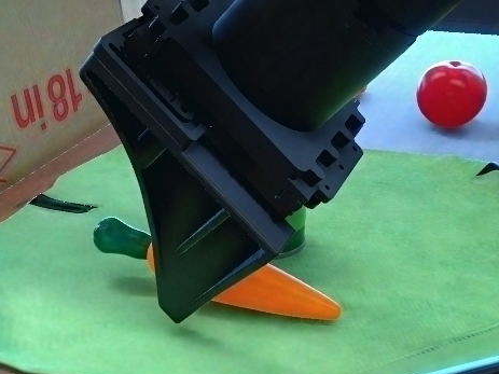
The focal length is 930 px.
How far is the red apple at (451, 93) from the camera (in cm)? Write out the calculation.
Actual span: about 4.5 cm
Opposite edges: (416, 93), (487, 93)
Span in pixels = 487 - 416 = 71 px
Depth = focal length * actual span / span in pixels = 930 * 4.5 / 71 = 58.9 cm
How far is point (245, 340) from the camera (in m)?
0.39
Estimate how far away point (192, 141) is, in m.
0.33
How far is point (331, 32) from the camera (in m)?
0.31
